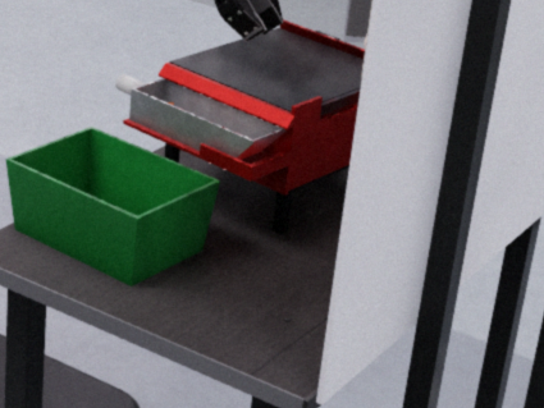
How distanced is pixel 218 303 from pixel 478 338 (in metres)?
1.770

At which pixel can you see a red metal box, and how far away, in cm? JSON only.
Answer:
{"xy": [318, 141], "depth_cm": 154.7}

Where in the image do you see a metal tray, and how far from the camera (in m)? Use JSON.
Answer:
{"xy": [146, 110], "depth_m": 1.553}

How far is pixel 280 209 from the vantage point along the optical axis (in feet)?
5.091

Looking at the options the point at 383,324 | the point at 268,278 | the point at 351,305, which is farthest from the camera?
the point at 268,278

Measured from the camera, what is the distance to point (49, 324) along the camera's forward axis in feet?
9.785

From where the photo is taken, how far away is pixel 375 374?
2.944m

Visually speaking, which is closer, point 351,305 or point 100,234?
point 351,305

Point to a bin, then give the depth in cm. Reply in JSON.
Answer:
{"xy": [122, 187], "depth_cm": 155.5}

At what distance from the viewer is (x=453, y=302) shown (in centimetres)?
142.5

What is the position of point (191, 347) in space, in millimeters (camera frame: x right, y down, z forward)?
(-73, 130, 1344)

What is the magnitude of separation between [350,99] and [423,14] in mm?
432

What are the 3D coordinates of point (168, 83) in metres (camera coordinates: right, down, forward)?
(-0.112, -0.130, 1.591)

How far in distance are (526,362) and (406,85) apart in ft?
6.262

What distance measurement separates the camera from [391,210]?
1.288 metres

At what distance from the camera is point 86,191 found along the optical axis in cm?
158.2

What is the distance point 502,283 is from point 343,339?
0.698 m

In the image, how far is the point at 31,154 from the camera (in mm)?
1497

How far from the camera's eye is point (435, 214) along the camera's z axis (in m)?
1.381

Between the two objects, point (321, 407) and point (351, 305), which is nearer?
point (351, 305)
